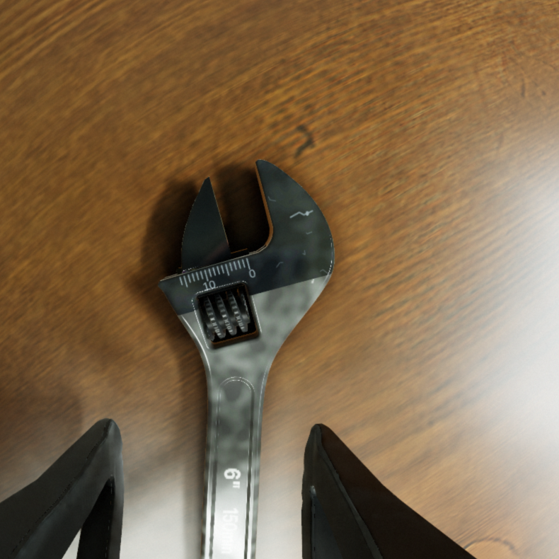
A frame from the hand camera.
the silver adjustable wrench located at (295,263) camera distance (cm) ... 9.7
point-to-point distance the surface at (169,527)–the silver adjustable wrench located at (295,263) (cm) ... 9.1
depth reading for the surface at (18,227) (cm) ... 9.9
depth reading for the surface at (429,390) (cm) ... 11.6
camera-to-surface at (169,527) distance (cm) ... 11.1
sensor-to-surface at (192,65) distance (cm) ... 10.1
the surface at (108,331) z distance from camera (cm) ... 10.4
